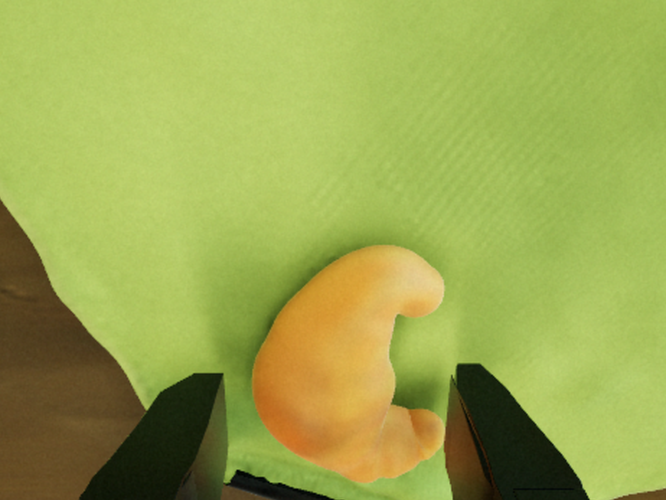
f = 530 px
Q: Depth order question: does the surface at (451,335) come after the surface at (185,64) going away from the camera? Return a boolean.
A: true
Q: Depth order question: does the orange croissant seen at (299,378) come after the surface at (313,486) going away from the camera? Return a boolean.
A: false
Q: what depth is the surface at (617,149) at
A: around 11.7 centimeters
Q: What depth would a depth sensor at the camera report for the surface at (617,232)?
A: around 12.7 centimeters
